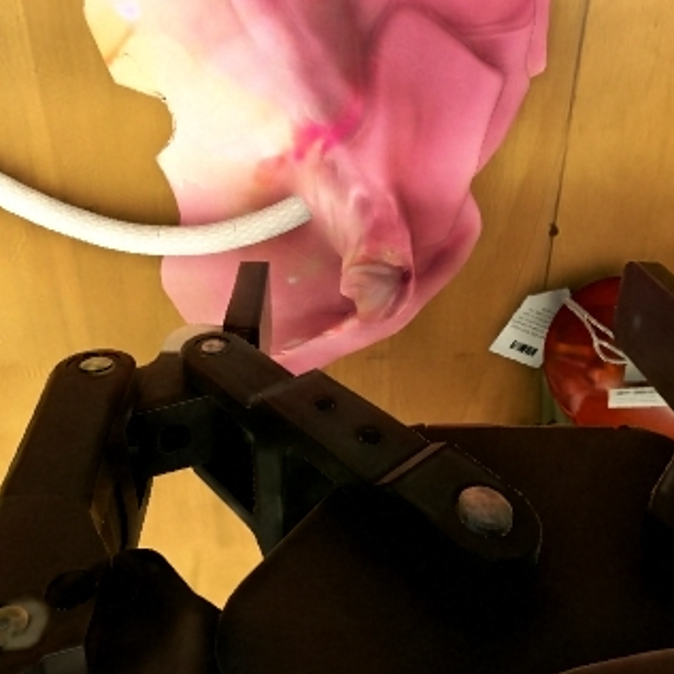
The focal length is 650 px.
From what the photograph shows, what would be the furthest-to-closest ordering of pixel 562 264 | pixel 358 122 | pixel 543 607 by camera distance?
1. pixel 562 264
2. pixel 358 122
3. pixel 543 607

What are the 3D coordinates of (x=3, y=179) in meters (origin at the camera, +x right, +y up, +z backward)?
(-0.145, 0.068, -0.270)

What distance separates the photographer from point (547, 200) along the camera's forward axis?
29.8cm

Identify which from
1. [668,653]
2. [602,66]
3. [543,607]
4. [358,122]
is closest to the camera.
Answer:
[668,653]

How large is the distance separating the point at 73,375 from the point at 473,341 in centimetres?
25.6

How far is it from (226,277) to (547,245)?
0.154m

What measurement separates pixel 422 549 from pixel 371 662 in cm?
1.3

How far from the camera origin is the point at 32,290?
0.309m

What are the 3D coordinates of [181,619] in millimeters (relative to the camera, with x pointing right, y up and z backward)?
(-17, -31, -74)

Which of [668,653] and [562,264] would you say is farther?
[562,264]

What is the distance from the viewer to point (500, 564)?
70 millimetres

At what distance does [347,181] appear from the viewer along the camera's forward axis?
0.808 feet

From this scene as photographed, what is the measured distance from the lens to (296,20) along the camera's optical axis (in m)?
0.199

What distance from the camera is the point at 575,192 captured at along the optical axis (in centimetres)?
29.6

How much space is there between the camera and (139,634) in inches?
2.86

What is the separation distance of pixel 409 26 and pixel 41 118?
16.6 centimetres

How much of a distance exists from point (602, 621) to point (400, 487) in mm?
24

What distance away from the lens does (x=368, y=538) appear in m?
0.081

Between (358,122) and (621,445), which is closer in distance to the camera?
(621,445)

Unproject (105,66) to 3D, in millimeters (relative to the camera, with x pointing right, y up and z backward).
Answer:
(-97, 113, -257)

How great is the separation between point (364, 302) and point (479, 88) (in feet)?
0.278

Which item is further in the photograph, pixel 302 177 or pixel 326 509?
pixel 302 177

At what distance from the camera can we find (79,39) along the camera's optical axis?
251mm
